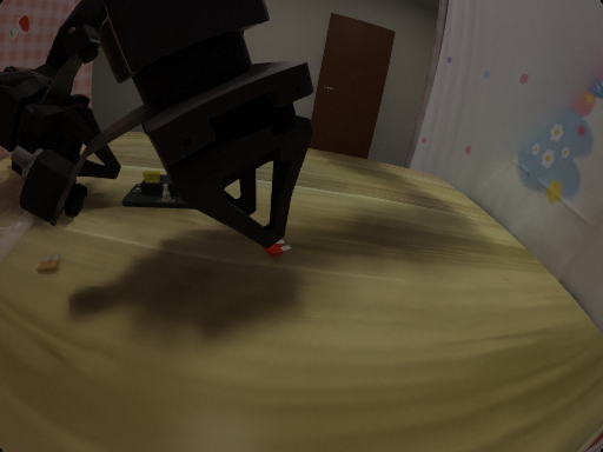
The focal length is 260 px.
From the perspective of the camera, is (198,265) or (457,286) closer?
(198,265)

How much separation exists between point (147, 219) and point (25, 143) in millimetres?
147

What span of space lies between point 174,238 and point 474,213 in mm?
446

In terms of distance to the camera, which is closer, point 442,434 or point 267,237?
point 442,434

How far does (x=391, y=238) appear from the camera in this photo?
9.81 inches

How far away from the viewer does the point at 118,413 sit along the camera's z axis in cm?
7.0

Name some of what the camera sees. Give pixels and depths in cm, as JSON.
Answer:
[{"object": "amber fuse", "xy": [52, 263], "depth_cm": 12.4}]

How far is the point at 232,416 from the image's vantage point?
0.087 m

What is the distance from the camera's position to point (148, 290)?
0.138 m

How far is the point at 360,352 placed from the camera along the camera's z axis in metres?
0.128

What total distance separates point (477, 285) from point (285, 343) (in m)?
0.187

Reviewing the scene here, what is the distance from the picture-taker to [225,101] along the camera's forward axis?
0.245 ft

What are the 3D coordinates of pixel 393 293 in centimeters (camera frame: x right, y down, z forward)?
(6.7, 4.9, 17.6)

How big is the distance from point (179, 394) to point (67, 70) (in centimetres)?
27.2

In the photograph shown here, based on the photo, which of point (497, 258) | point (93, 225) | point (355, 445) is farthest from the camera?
point (497, 258)

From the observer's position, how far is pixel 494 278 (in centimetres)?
21.2

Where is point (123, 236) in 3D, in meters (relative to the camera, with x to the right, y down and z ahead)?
(-0.146, 0.008, 0.177)

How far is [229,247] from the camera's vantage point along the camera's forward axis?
0.630 ft
